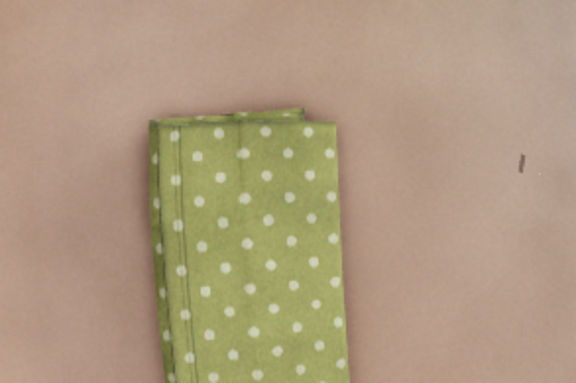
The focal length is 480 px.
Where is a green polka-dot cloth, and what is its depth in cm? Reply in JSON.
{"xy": [234, 199], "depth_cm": 37.5}
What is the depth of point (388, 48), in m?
0.419
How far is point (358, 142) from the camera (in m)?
0.414
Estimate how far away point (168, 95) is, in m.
0.383
